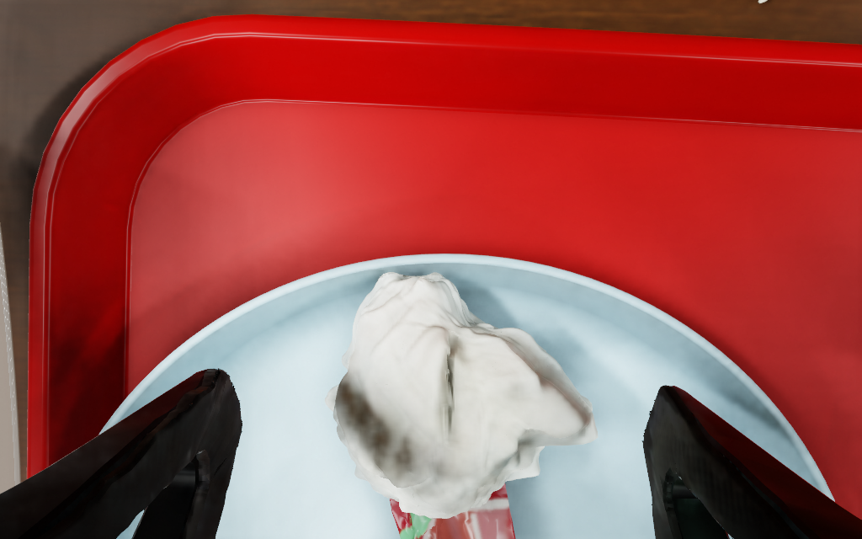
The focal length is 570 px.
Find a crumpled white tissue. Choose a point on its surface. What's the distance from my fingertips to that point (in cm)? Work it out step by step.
Where the fingertips would meet: pixel (439, 409), depth ≈ 9.7 cm
Crumpled white tissue: pixel (453, 427), depth ≈ 10.8 cm
Ahead = object depth − fingertip depth = 10.8 − 9.7 = 1.1 cm
Right of the fingertips ≈ 0.3 cm
Down from the fingertips ≈ 0.6 cm
Straight-line distance = √(ahead² + right² + down²) = √(1.1² + 0.3² + 0.6²) = 1.3 cm
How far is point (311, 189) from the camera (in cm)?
14.3
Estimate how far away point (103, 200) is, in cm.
13.8
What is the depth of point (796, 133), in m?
0.140
